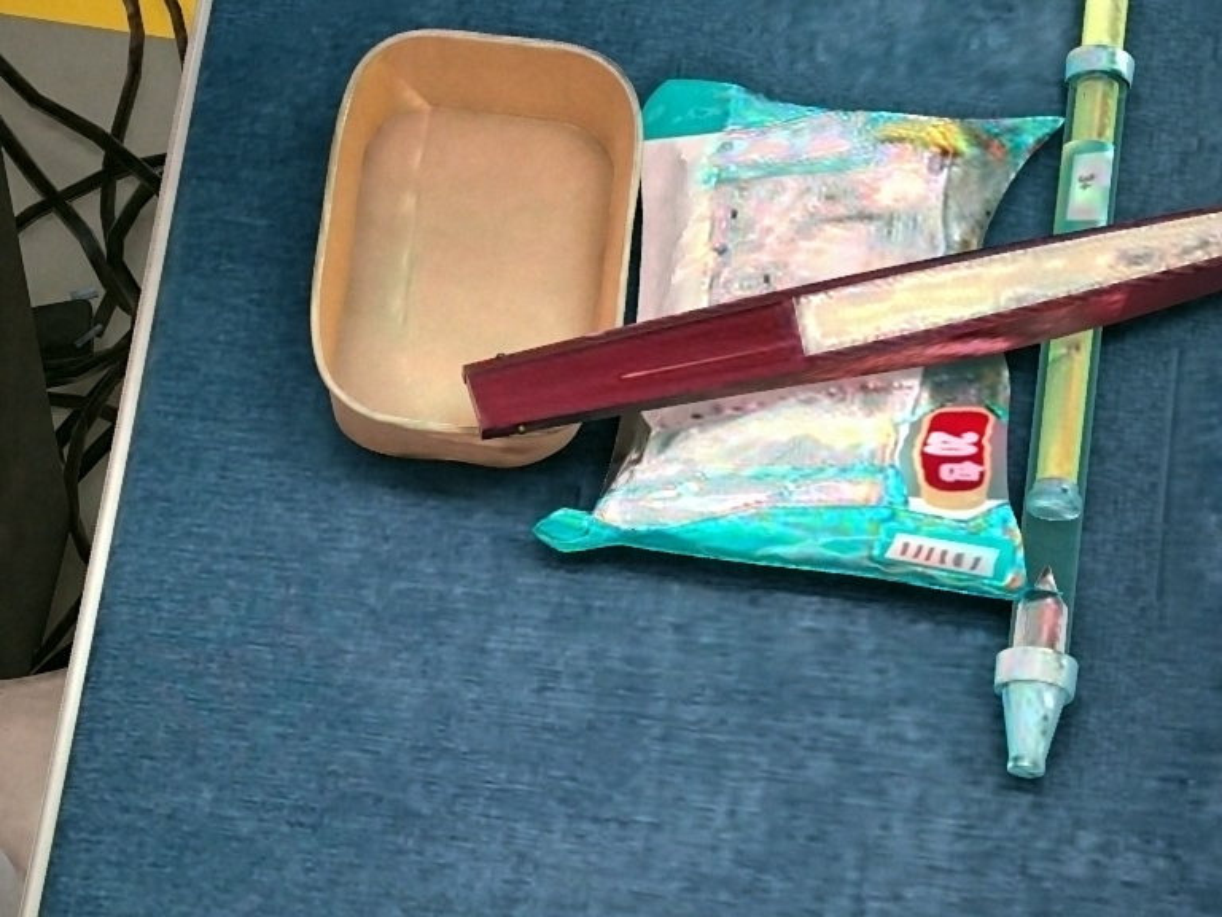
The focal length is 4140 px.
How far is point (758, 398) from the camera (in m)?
1.582
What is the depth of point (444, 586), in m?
1.577
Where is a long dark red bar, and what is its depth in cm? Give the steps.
Position in the image: (1058, 293)
Edge pixels: (838, 277), (858, 377)
Size in pixels = sqrt((858 - 838)**2 + (377 - 277)**2) = 102 px
Real size ~ 3.9 cm
Distance = focal length * real size / size in pixels = 4140 * 3.9 / 102 = 158.3 cm
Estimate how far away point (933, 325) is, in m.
1.566
